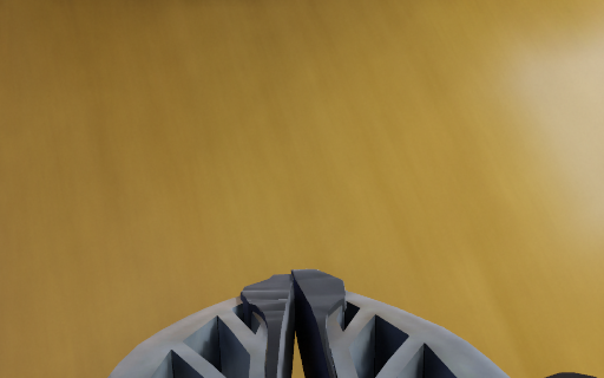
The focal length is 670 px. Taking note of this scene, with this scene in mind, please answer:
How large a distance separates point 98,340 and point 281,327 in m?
0.104

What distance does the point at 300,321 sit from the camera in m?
0.112

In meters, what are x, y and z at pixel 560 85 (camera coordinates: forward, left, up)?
(0.218, -0.084, 0.034)

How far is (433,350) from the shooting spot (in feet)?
0.269

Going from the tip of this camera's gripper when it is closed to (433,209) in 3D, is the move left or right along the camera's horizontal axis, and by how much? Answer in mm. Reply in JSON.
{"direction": "right", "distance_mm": 40}

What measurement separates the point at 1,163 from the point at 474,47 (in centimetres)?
15.6

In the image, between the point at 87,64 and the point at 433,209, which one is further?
the point at 87,64

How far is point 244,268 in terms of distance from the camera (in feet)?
0.614

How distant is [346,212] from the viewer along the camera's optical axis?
196 millimetres

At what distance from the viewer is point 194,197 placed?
19.8 cm

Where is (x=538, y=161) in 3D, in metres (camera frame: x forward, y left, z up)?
(0.204, -0.072, 0.008)

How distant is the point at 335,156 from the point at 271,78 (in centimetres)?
3.6

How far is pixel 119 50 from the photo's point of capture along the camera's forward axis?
8.87 inches

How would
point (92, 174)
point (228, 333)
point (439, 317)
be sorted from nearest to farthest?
point (228, 333)
point (439, 317)
point (92, 174)

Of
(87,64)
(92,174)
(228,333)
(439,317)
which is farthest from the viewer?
(87,64)

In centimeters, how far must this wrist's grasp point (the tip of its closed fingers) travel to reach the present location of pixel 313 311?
3.0

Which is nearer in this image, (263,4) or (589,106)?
(589,106)

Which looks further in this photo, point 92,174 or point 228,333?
point 92,174

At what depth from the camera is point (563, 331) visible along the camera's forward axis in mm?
178

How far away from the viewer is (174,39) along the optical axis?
0.227 metres

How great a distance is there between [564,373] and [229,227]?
0.137 meters

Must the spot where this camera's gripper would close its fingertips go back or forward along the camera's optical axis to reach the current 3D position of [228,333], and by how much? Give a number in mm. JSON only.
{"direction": "back", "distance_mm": 31}

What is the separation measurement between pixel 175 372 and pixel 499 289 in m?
0.122

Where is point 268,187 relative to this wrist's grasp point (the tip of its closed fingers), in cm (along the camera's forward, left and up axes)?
(7.5, 0.9, 2.4)

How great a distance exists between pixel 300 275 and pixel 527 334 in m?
0.089

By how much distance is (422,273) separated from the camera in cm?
18.6

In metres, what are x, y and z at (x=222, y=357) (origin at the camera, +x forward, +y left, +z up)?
(0.100, 0.012, -0.025)
